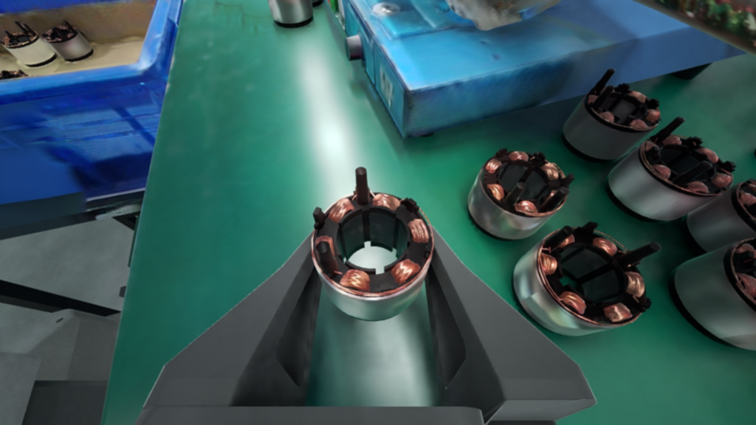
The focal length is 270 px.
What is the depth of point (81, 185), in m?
0.391
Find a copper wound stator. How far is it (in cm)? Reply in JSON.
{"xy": [678, 181], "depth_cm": 15.6}
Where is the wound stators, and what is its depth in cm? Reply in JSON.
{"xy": [30, 44], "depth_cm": 44.6}
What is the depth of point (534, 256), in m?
0.139
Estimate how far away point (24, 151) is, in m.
0.327
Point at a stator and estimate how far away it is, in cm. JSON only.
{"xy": [385, 301], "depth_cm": 9.9}
